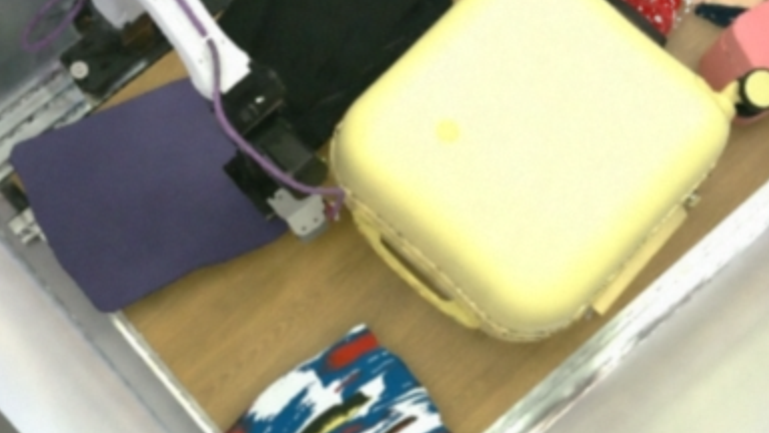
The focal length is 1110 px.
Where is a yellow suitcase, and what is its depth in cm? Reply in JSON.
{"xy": [477, 139], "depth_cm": 133.8}
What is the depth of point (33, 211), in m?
1.497
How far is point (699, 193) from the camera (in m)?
1.587
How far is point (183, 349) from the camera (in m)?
1.513
